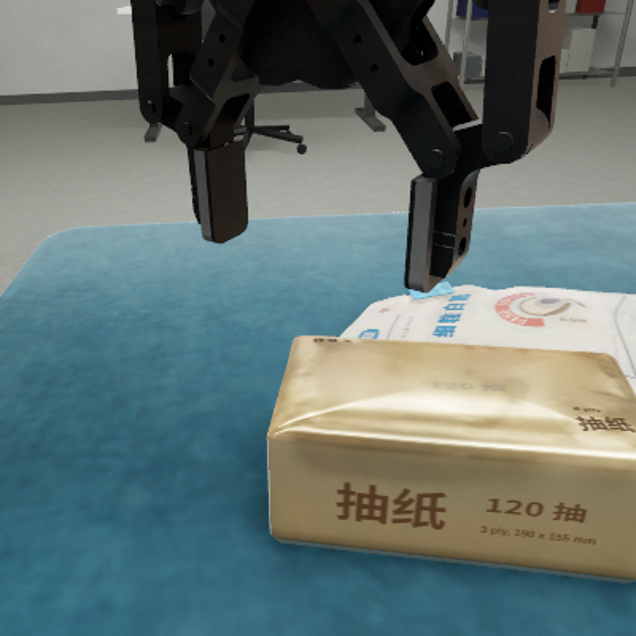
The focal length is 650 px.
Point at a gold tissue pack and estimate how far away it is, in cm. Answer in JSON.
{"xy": [342, 473], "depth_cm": 27.7}
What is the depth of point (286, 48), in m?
0.199
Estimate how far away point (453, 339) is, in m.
0.427
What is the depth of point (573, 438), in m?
0.259
